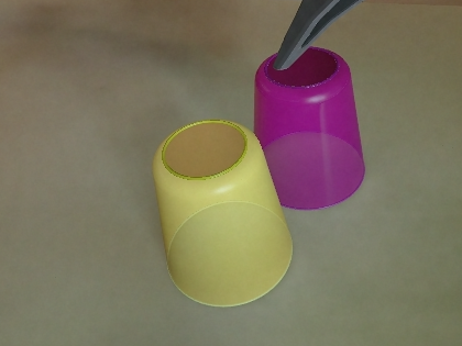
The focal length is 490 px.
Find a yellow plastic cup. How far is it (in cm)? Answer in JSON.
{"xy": [219, 219], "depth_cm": 23.7}
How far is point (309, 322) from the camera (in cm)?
25.9
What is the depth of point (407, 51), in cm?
43.4
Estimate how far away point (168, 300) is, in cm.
28.1
